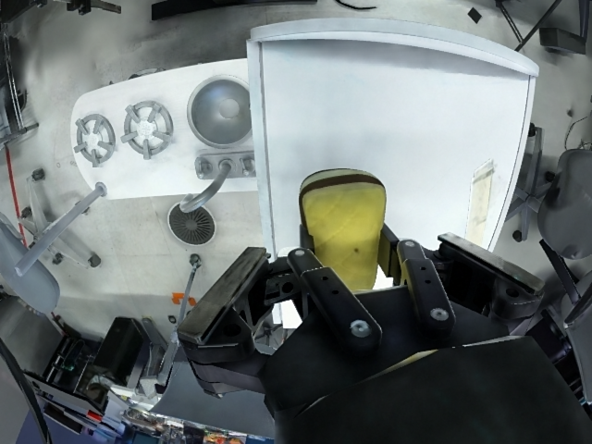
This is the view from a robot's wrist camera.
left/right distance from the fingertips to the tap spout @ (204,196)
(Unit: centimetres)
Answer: Left 18.5 centimetres
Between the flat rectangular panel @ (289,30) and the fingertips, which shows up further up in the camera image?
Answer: The flat rectangular panel @ (289,30)
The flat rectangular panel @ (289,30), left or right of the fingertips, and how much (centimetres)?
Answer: Left 3.2 centimetres
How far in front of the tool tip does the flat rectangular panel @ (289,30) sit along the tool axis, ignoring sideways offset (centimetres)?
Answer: 1.5 centimetres
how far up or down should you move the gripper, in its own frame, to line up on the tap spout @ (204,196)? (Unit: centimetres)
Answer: Down 6.1 centimetres
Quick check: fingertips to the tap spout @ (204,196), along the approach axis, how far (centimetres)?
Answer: 30.2 centimetres
